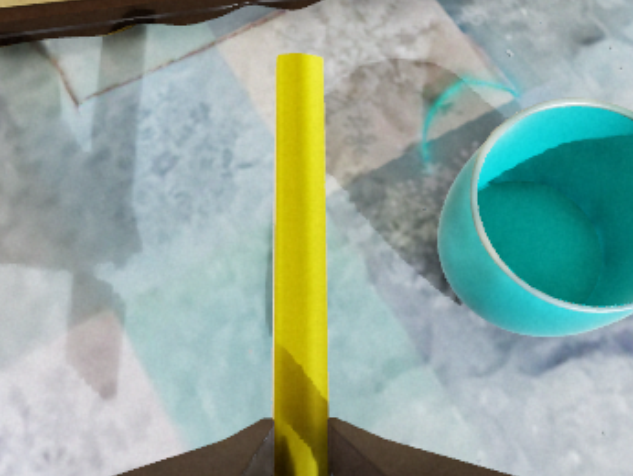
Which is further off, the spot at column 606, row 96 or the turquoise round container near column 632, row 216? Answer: spot at column 606, row 96
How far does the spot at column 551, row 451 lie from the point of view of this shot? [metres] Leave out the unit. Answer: 0.194
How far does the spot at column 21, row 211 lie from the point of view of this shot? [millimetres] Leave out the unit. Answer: 222
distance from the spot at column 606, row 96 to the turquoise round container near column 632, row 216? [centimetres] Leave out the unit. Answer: 6.7
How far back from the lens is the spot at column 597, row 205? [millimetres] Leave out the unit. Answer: 221
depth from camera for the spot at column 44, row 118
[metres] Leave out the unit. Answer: 0.238
